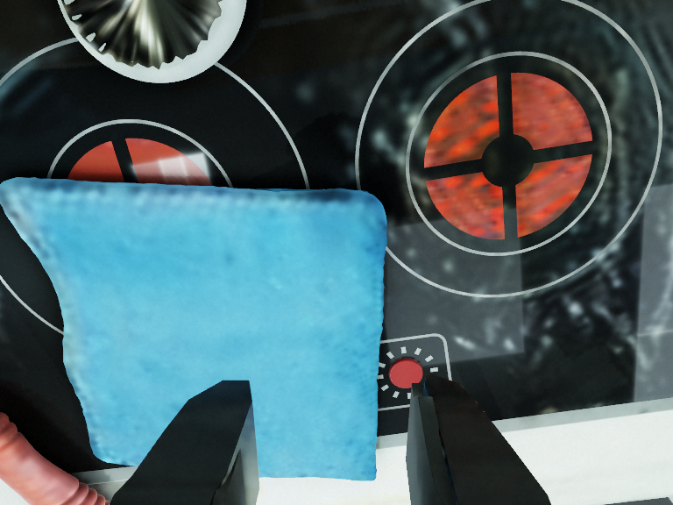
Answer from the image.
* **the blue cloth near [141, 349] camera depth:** 17.4cm.
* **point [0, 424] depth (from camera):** 18.3cm.
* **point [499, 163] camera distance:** 15.7cm.
